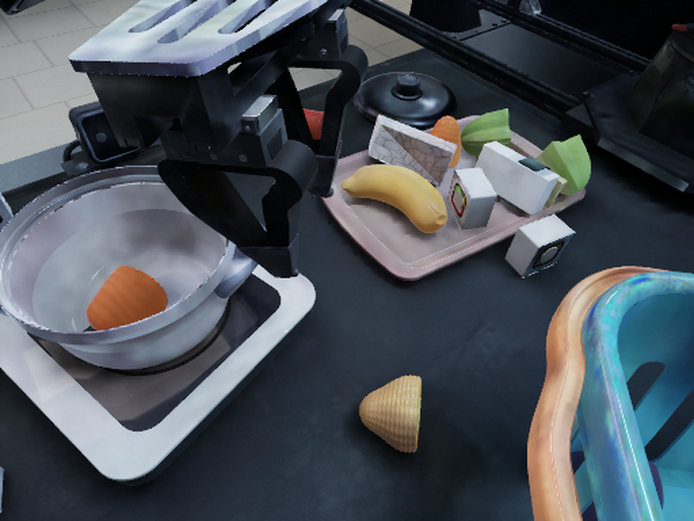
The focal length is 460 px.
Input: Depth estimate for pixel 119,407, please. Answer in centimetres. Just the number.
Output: 24
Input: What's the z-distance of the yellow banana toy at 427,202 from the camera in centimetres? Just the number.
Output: 36
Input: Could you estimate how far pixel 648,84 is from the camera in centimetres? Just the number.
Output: 44
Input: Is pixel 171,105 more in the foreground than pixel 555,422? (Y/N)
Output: Y
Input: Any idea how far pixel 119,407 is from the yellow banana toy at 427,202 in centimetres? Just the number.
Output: 25
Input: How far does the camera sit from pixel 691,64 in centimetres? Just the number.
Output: 39
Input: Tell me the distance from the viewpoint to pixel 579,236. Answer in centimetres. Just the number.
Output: 39
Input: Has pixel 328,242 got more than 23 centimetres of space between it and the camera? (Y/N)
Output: Y
